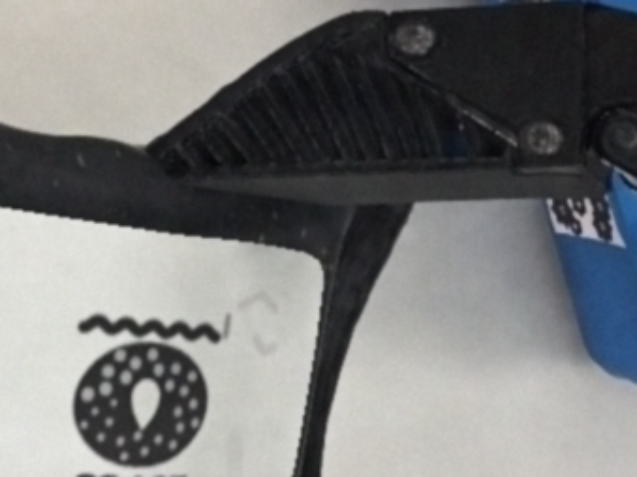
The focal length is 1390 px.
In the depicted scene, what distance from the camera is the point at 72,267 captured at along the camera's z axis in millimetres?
200

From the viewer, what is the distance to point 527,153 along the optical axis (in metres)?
0.193

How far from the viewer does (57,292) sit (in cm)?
19.8

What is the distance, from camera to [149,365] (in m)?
0.208

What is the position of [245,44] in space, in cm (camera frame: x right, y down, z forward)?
(-2.4, -6.3, 44.7)

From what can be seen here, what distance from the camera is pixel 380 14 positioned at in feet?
0.669

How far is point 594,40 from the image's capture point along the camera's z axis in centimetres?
19.2

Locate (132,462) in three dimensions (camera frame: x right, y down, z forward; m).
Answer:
(-0.028, 0.033, 0.206)

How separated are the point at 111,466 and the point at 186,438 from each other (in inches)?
0.53

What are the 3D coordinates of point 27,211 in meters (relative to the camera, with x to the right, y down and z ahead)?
(-0.041, -0.004, 0.196)

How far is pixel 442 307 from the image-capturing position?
1.574 ft

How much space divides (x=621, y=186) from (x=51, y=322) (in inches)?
10.63

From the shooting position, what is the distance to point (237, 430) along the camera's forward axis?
21.9 cm

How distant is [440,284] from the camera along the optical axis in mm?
480
